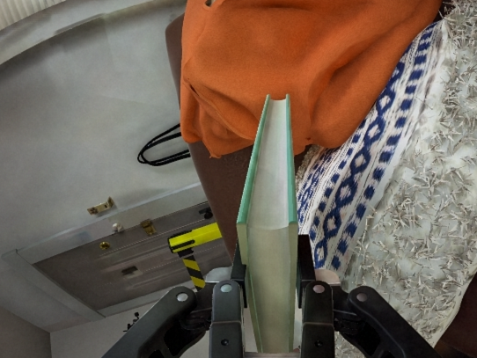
What's the planar correction from the current tool axis to the point at (306, 14)?
1. right: 2 inches, up: 6 inches 2. right: 2 inches, down: 6 inches 3. left: 2 inches, up: 6 inches 4. left: 2 inches, down: 6 inches
Answer: 1
Align with the point at (282, 27): left or right?
1. left 2. right
Answer: 2
which way to nudge the arm for the point at (346, 186), left or right
1. left 2. right
Answer: 2
My camera shows the point at (282, 27); should I move up or down in this frame to point straight at it?
1. up 2. down
Answer: 1
